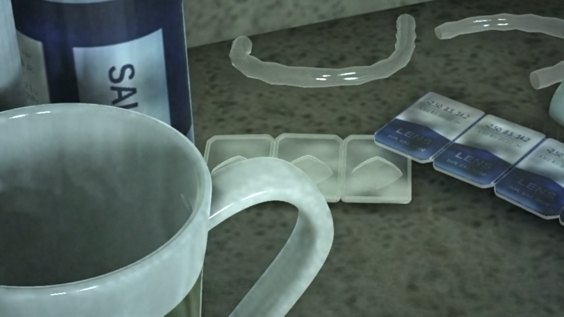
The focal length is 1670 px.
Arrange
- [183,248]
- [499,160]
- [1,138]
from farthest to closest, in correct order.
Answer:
[499,160], [1,138], [183,248]

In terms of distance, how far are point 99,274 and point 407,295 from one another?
0.416 feet

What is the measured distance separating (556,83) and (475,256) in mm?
131

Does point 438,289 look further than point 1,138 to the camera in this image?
Yes

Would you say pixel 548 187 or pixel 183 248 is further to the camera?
pixel 548 187

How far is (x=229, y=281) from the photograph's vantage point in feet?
2.068

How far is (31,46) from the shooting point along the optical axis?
1.918 ft

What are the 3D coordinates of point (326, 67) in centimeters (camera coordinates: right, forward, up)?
(2.0, 75.4, 4.1)

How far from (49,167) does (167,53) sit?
0.258 feet

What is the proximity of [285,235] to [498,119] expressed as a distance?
0.109 metres

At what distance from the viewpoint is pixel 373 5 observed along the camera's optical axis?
2.581ft

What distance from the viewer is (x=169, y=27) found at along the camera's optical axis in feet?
1.935

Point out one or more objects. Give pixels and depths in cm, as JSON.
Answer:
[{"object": "clear retainer", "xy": [240, 55], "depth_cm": 74.8}]

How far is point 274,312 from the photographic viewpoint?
0.534 metres

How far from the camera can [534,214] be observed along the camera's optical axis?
0.660 metres

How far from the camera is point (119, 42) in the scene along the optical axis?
0.577 m

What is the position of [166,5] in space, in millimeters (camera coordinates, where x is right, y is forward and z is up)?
(-40, 585, 54)

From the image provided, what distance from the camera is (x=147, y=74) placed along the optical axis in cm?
59.0
